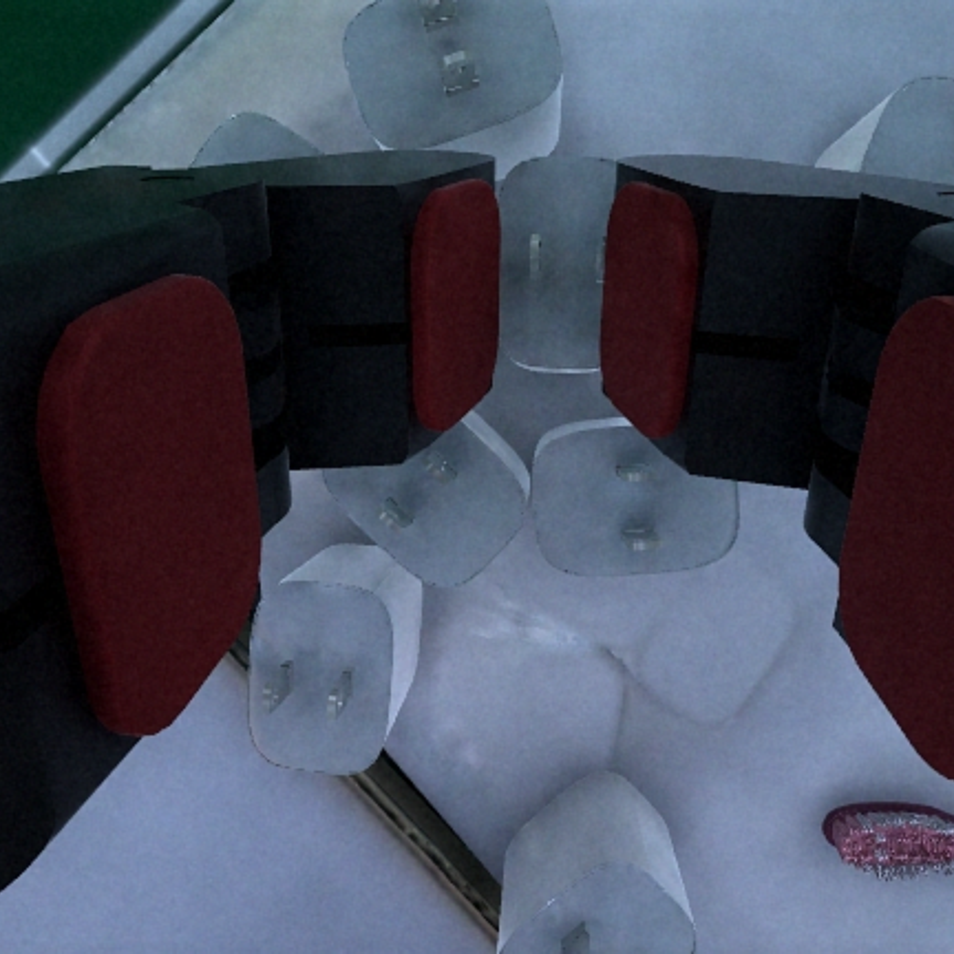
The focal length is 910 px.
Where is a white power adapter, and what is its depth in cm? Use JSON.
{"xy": [303, 643], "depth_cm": 18.9}
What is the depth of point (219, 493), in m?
0.08
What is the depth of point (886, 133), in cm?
17.2
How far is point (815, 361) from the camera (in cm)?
11.5
